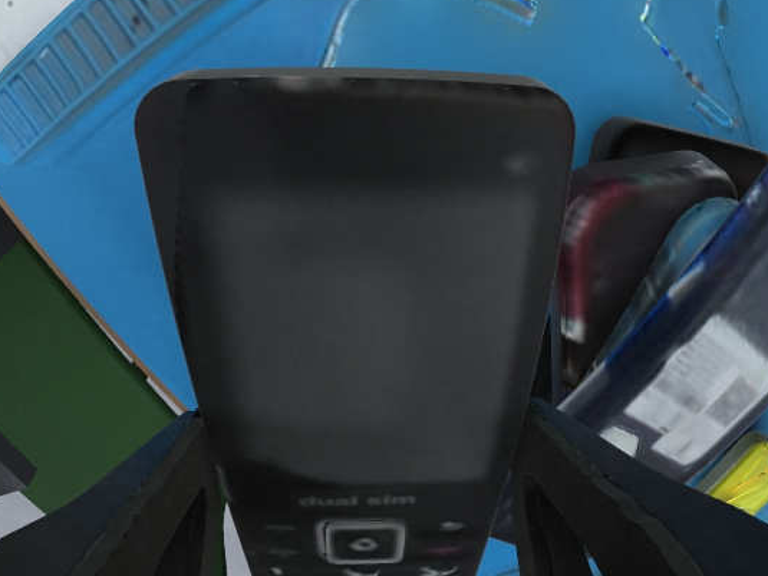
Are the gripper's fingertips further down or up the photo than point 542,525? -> up
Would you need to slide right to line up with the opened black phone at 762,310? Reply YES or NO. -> YES
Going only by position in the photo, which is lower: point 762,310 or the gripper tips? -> the gripper tips
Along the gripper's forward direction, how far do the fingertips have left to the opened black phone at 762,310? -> 2.3 centimetres
